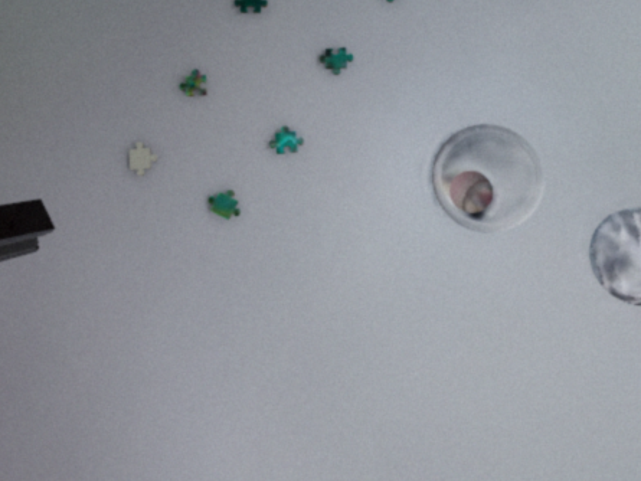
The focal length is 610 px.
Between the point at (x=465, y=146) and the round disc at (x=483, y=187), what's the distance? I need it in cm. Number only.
2.9

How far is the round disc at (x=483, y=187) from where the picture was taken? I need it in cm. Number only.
38.7

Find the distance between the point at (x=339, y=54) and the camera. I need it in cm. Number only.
38.9

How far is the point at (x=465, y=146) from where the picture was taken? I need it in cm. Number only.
38.1

